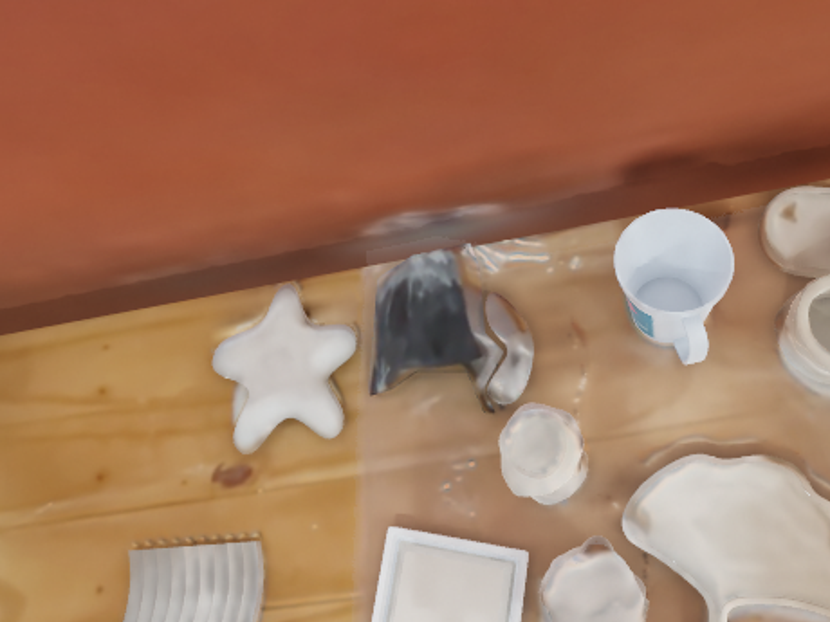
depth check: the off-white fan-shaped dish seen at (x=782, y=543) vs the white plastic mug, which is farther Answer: The white plastic mug
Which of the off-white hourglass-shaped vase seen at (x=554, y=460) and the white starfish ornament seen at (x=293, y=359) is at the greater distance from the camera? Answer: The white starfish ornament
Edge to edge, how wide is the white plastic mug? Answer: About 8.2 centimeters
